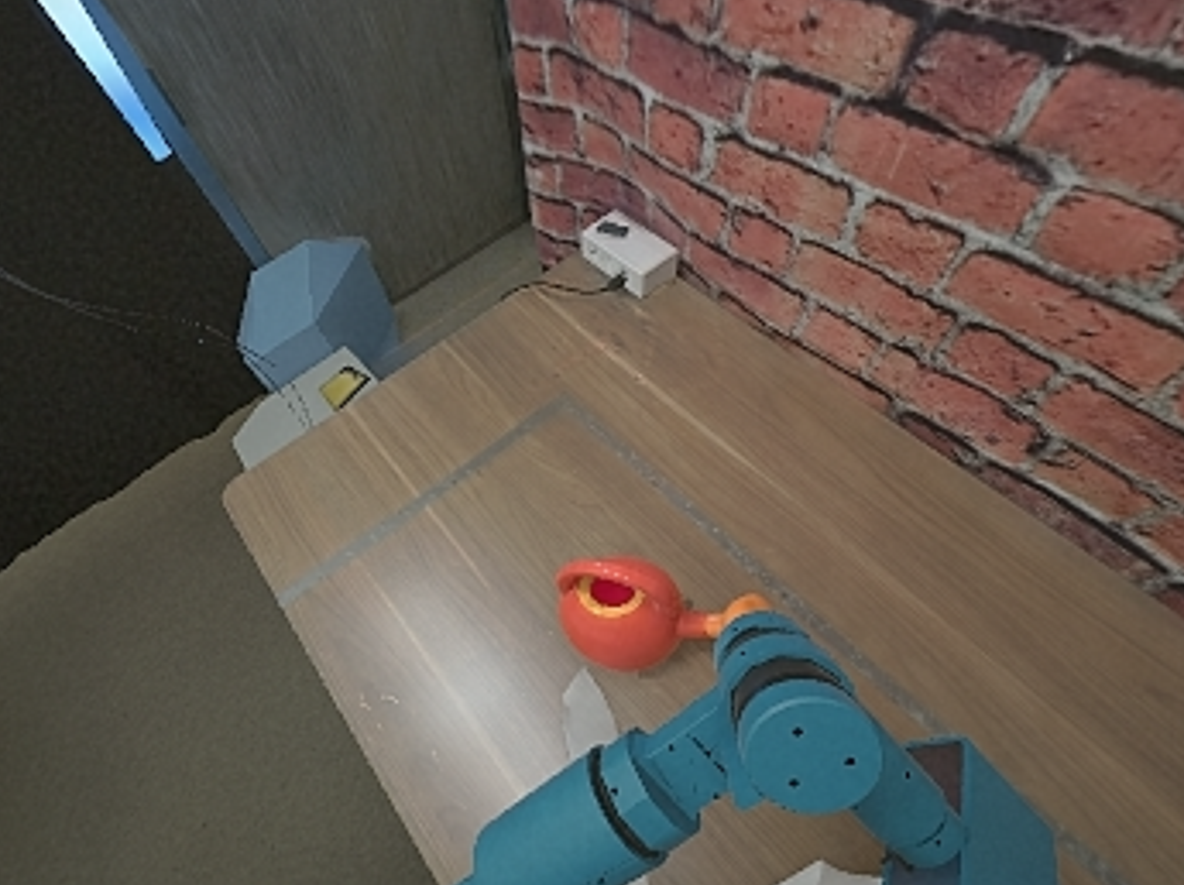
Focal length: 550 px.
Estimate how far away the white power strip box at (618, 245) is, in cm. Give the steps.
Actual span ≈ 14.5 cm
Edge pixels: (592, 226), (667, 281)
Span in the image = √((667 − 592)² + (281 − 226)²) = 93 px
Depth = focal length × actual span ÷ span in the image = 550 × 14.5 ÷ 93 = 85.8 cm
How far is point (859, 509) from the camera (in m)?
0.640
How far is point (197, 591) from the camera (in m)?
1.715
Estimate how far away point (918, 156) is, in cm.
48.0
